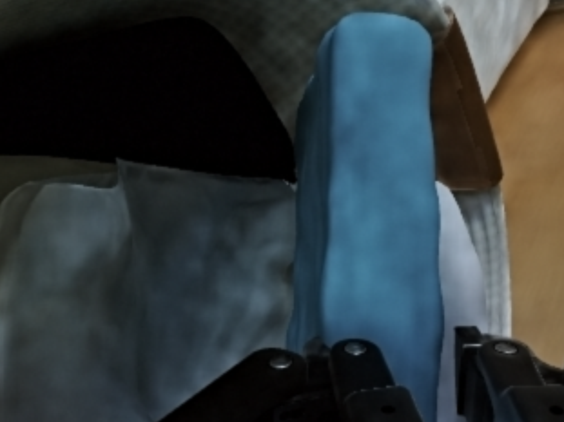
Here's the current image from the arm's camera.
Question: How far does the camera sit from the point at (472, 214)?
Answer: Somewhere near 35.4 centimetres.

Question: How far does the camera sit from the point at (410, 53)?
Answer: Somewhere near 14.3 centimetres.

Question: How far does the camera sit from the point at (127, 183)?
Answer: Somewhere near 19.0 centimetres.

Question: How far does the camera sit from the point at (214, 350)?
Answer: Somewhere near 26.6 centimetres.

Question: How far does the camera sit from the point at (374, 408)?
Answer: Somewhere near 9.2 centimetres.

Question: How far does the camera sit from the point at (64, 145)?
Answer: Somewhere near 20.4 centimetres.

